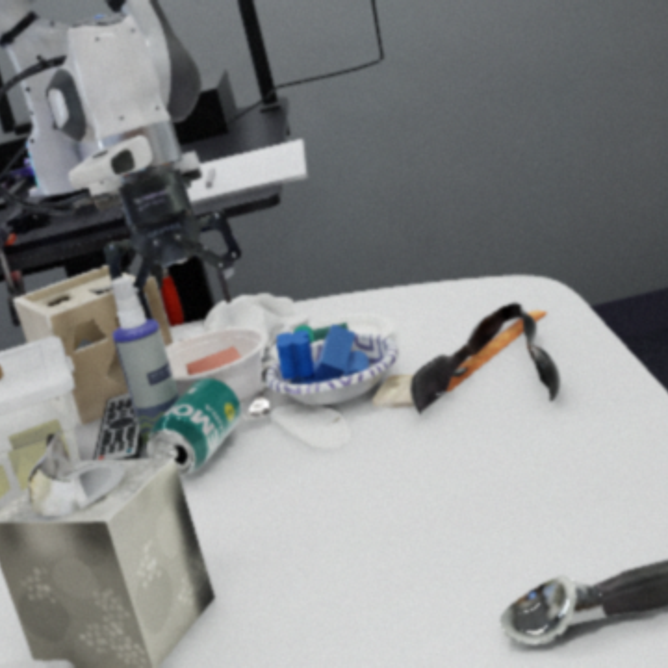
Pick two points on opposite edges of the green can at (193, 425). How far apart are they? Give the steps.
True size ≈ 6.5 cm
Edges: (170, 406), (218, 446)
Size in the image = √((218 - 170)² + (446 - 406)²) = 62 px
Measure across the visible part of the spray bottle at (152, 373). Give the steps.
True size ≈ 4.9 cm
Edges: (126, 381), (170, 369)
Size in the image = √((170 - 126)² + (381 - 369)²) = 46 px
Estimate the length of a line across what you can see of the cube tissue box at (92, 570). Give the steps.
True size ≈ 15.3 cm
Edges: (10, 595), (198, 540)
Size in the image = √((198 - 10)² + (595 - 540)²) = 196 px
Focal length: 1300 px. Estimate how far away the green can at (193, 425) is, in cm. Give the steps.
Depth = focal length × true size / size in the image = 1300 × 6.5 / 62 = 136.3 cm
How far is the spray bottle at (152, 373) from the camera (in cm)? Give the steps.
Depth = focal length × true size / size in the image = 1300 × 4.9 / 46 = 138.5 cm
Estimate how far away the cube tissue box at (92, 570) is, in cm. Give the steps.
Depth = focal length × true size / size in the image = 1300 × 15.3 / 196 = 101.5 cm
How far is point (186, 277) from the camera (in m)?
2.765
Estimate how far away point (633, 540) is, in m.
1.006
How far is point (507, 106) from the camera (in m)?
3.245
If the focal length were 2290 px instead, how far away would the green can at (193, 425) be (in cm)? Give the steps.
Depth = focal length × true size / size in the image = 2290 × 6.5 / 62 = 240.1 cm
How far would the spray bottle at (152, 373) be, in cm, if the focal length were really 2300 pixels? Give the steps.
Depth = focal length × true size / size in the image = 2300 × 4.9 / 46 = 245.0 cm
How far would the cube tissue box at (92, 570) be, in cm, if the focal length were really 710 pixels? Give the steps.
Depth = focal length × true size / size in the image = 710 × 15.3 / 196 = 55.4 cm
